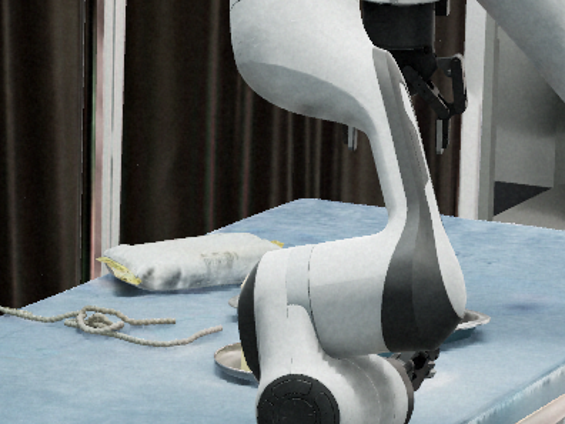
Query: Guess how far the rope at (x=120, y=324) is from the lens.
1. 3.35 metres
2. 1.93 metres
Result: 1
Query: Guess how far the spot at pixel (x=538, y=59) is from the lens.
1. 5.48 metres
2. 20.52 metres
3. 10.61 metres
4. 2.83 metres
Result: 4
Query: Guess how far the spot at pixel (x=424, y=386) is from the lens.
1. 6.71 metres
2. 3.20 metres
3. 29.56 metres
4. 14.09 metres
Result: 2
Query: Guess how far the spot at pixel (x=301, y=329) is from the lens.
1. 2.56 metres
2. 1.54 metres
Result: 1
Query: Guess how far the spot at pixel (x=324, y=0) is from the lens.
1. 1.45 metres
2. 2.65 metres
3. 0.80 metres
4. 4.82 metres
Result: 2
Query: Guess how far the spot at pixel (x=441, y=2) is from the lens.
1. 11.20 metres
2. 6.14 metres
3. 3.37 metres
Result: 3
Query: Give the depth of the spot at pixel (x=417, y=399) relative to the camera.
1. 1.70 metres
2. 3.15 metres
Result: 2
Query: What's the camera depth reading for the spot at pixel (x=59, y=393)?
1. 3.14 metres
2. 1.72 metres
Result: 1
